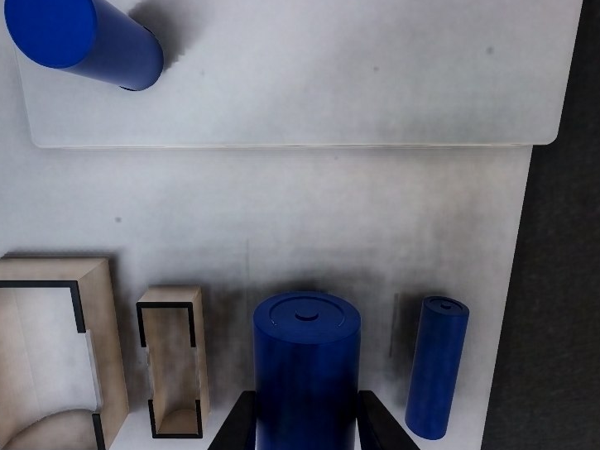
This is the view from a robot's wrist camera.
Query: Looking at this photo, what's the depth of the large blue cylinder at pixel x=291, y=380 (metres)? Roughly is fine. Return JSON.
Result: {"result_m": 0.10}
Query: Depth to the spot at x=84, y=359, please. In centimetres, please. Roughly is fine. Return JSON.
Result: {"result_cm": 13}
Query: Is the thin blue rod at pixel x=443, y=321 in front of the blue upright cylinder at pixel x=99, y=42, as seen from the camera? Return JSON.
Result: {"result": false}
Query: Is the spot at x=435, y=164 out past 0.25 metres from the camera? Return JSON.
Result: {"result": false}
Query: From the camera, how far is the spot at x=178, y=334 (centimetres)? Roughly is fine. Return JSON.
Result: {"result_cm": 13}
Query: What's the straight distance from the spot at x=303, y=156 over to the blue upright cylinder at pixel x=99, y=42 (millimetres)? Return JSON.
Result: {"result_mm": 67}
